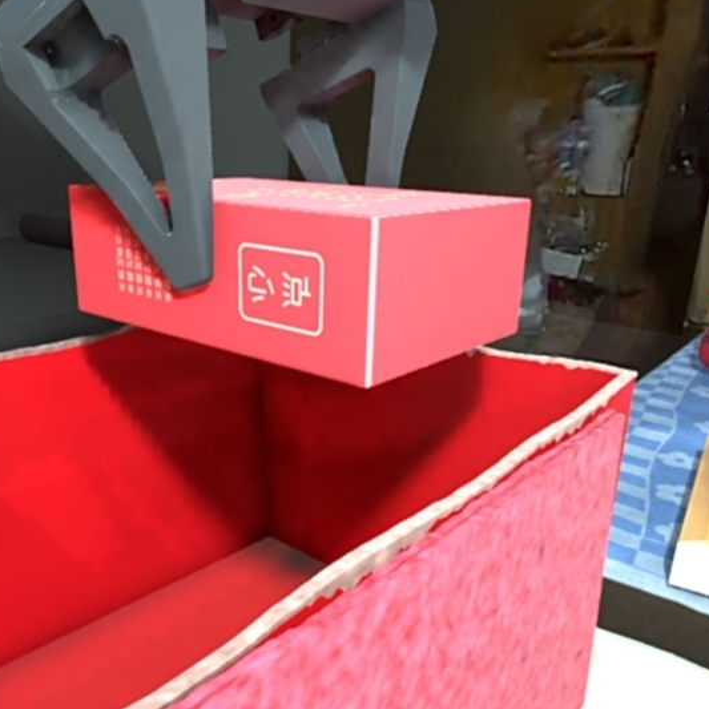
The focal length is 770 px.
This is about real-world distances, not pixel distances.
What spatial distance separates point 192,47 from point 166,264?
0.183 ft

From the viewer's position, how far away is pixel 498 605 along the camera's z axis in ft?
0.594

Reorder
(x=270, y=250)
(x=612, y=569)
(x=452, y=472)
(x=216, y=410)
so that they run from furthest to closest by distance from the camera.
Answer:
(x=612, y=569) → (x=216, y=410) → (x=452, y=472) → (x=270, y=250)

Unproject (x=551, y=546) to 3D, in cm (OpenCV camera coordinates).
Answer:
(5.2, 5.1, 20.2)

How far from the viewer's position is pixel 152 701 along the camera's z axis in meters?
0.108

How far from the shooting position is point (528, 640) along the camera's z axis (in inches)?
7.97

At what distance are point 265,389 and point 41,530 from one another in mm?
124

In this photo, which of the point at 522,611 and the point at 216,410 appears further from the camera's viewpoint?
the point at 216,410

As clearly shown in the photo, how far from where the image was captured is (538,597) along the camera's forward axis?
0.663 ft

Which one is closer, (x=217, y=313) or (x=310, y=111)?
(x=217, y=313)

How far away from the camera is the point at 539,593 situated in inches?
7.96

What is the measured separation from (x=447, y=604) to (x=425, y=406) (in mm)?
155

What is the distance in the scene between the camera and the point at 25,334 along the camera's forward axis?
1.735m

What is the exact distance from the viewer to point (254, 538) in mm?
381

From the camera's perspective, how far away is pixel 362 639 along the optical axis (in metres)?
0.134

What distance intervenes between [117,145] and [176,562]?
0.200 m

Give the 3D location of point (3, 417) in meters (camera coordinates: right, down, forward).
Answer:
(-0.125, 0.022, 0.266)

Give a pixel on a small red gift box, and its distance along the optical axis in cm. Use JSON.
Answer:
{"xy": [283, 278], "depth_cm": 19.1}
